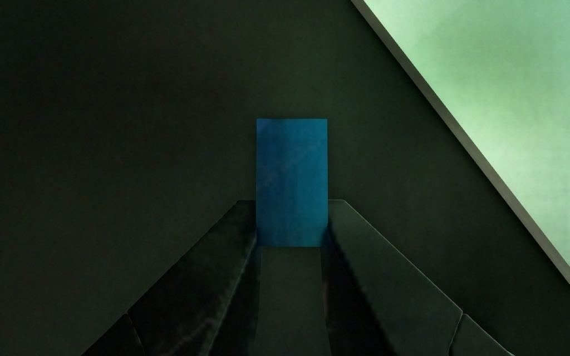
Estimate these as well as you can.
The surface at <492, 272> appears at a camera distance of 10.8 centimetres.
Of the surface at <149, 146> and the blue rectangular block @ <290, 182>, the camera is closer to the blue rectangular block @ <290, 182>.
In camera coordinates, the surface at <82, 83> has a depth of 11.2 centimetres.
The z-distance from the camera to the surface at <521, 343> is 10.7 centimetres.
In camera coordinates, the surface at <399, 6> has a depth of 10.7 centimetres.
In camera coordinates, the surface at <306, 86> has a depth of 11.2 centimetres.
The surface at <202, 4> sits 11.4 centimetres from the camera.
